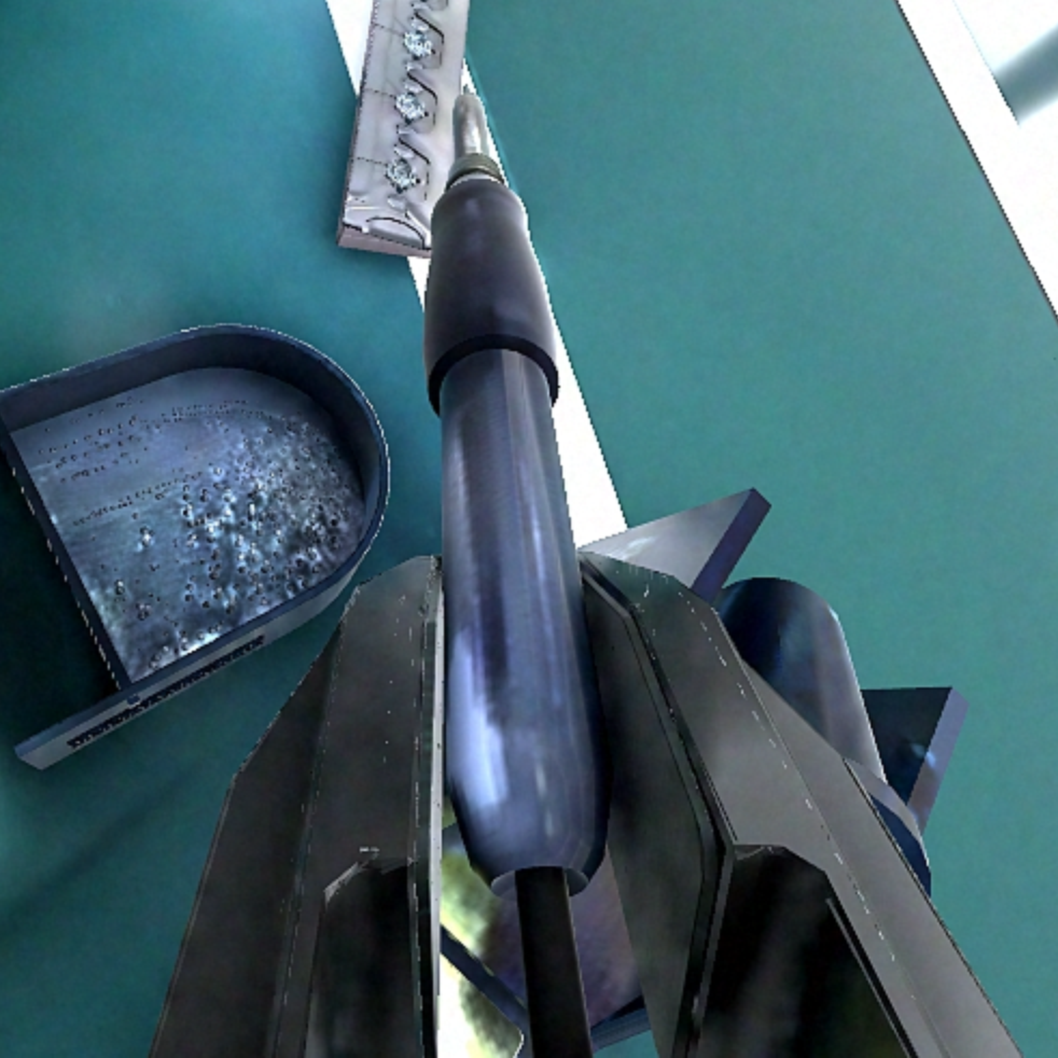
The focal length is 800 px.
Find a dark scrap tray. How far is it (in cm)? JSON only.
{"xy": [179, 520], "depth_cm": 21.6}
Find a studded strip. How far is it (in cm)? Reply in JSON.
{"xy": [412, 143], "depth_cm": 27.6}
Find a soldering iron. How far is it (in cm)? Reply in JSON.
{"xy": [526, 750], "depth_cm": 7.0}
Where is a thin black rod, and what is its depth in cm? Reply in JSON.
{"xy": [546, 1011], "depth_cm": 5.8}
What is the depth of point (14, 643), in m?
0.195
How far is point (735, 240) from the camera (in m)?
0.344
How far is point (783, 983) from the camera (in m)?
0.053
